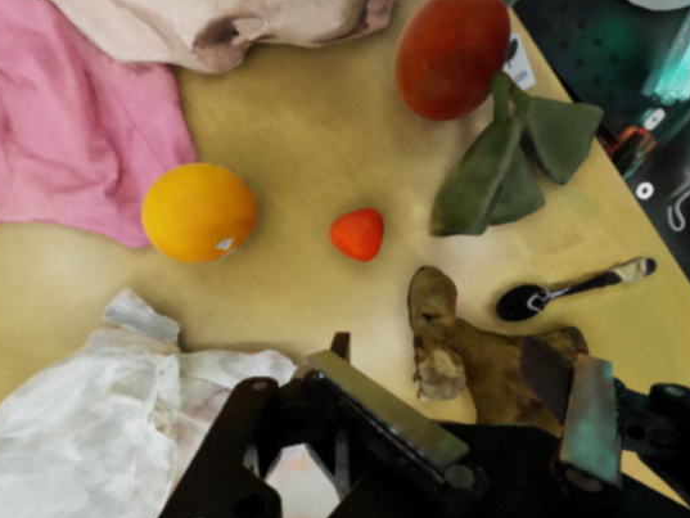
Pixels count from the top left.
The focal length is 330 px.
> Work out how far the black spoon near 514,309 is from the red fruit near 347,232. Round it. Don't use digits.
Seventeen centimetres
> how far away is the orange fruit near 185,206 from the camera in this shot
Round it. Don't use digits.
Twenty-two centimetres
> i need the depth for the black spoon near 514,309
Round it. Don't use digits.
Twenty-eight centimetres
> dist the orange fruit near 185,206 to the spot at pixel 464,192? Round it. Don't use digits.
Nineteen centimetres
> camera to the red fruit near 347,232 distance pls
Round it. Don't use digits.
Twenty-five centimetres
> i need the depth for the spot at pixel 401,291
Round it. Don't use digits.
Twenty-nine centimetres
